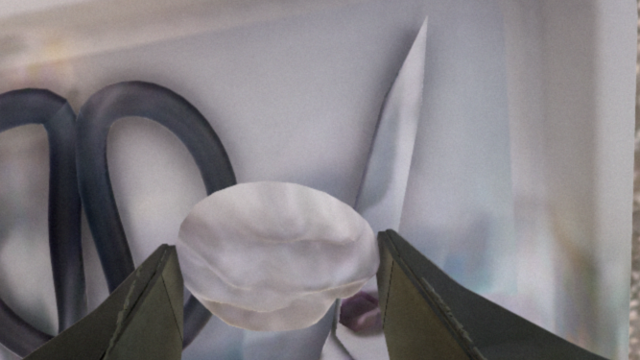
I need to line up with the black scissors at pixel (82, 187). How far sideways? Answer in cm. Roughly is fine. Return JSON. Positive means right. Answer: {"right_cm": -5}
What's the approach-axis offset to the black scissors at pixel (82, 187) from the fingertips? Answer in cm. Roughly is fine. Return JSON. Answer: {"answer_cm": 4}
